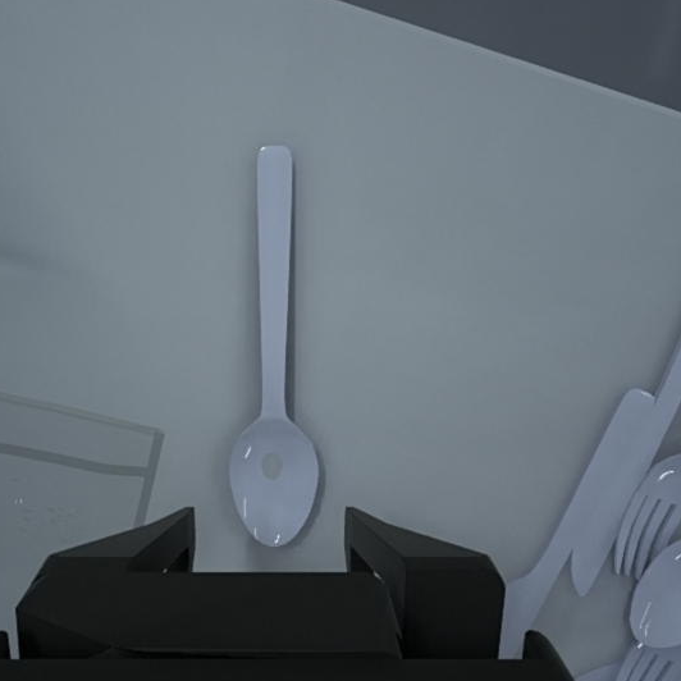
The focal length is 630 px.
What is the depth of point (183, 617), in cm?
11.5
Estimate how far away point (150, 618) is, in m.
0.115
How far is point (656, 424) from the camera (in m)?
0.238
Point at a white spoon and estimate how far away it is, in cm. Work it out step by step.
Pixel: (257, 508)
Edges: (273, 146), (273, 546)
Apparent span = 546 - 146 = 400 px
True span ≈ 15.1 cm
Distance = focal length × true span / apparent span = 630 × 15.1 / 400 = 23.8 cm
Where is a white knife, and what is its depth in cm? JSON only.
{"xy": [549, 566], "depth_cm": 25.3}
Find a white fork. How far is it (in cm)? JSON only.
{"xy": [677, 474], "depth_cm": 24.3}
